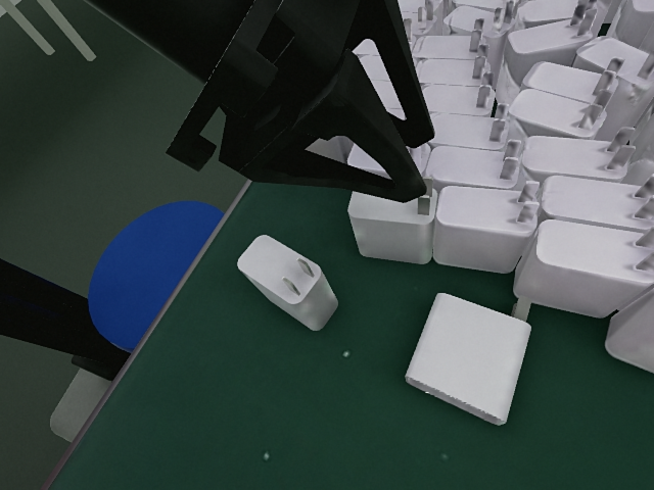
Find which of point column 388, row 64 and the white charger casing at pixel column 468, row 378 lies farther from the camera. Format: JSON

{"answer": "white charger casing at pixel column 468, row 378"}

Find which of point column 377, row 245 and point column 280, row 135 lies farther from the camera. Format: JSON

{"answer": "point column 377, row 245"}

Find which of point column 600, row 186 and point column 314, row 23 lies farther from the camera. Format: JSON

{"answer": "point column 600, row 186"}

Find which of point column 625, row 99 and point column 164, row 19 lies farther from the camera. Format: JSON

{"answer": "point column 625, row 99"}

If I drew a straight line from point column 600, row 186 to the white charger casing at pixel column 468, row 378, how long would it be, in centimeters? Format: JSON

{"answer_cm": 12.2}

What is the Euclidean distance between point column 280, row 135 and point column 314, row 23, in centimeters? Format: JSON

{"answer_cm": 3.5}

